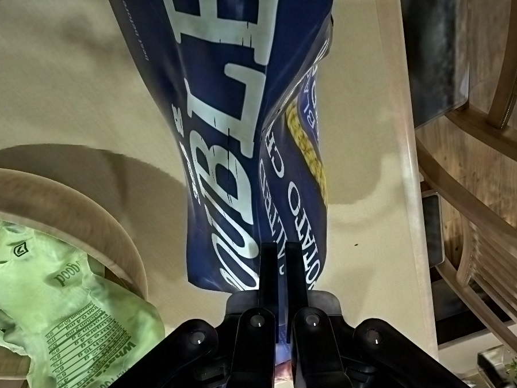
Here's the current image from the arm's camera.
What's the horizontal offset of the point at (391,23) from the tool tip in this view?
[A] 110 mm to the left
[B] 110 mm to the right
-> [B]
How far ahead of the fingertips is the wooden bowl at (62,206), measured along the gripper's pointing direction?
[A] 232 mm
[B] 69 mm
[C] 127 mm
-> [C]
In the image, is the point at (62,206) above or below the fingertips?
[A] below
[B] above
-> [B]
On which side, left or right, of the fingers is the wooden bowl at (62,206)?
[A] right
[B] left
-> [B]
